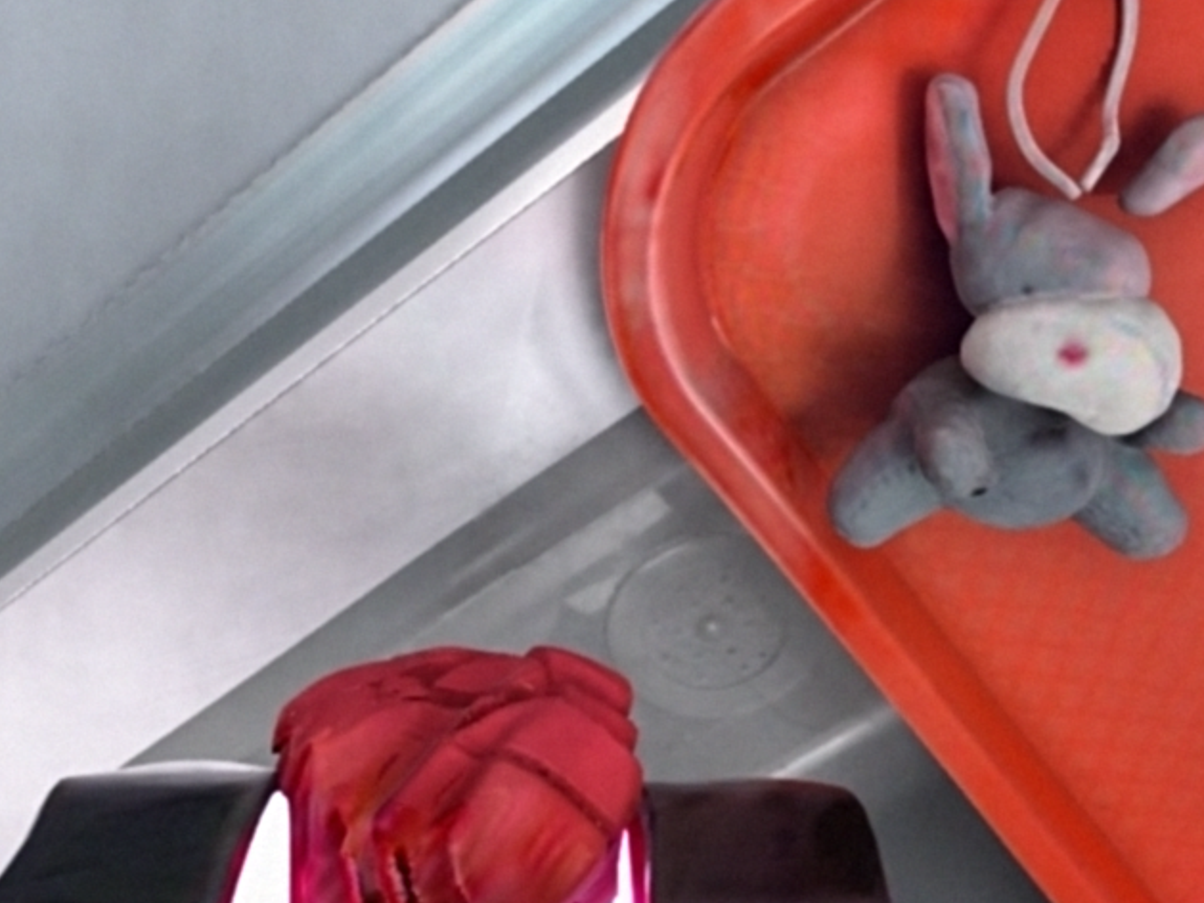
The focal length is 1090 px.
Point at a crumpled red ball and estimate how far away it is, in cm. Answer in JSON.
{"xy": [466, 852], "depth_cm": 11.9}
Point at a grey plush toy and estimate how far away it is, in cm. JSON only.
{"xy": [1044, 427], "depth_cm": 17.4}
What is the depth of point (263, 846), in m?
0.126
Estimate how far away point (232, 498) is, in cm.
22.4
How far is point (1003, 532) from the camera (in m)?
0.219
